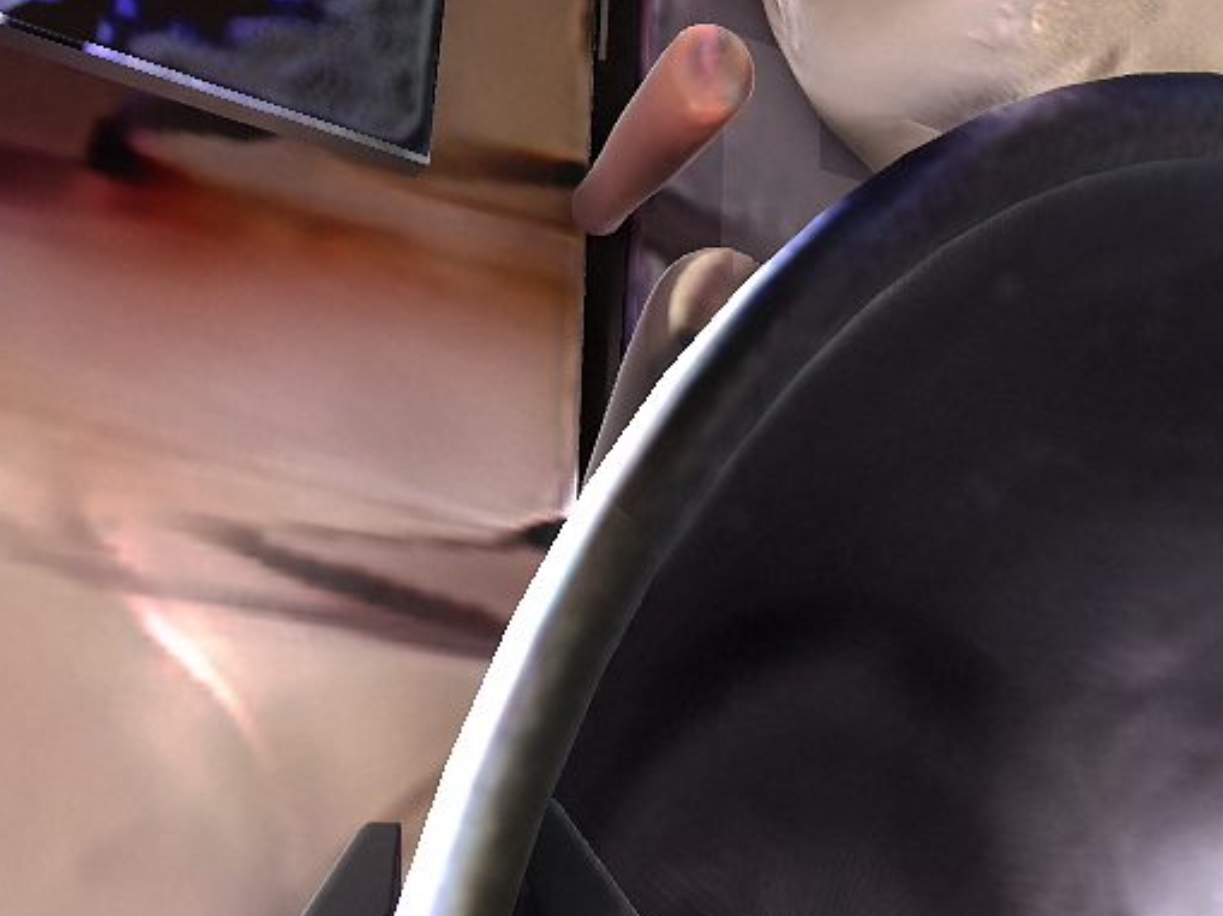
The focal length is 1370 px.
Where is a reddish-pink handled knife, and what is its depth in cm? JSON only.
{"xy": [710, 54], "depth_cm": 26.3}
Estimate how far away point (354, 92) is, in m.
0.262
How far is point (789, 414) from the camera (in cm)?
13.4
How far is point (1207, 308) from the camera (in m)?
0.143
